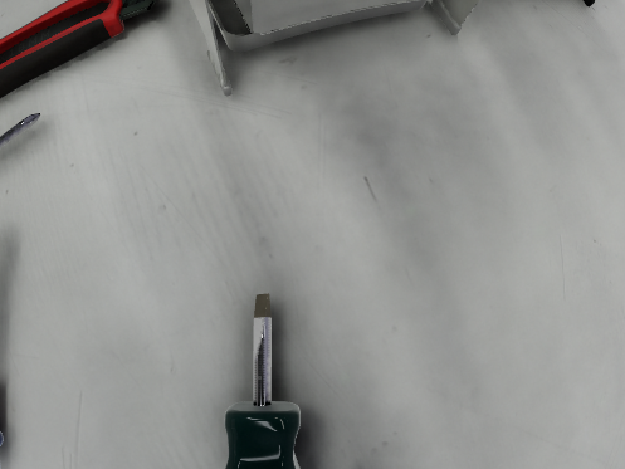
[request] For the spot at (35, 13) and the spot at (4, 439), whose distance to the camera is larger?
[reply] the spot at (35, 13)
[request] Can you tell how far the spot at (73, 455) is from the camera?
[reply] 4.6 in
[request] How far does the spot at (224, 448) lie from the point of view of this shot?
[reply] 4.9 in
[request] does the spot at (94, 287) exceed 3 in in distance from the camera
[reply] yes
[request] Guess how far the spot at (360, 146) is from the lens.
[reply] 5.7 in
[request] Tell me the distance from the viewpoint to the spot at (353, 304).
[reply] 5.3 in
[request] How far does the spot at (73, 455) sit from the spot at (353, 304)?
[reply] 5.2 in
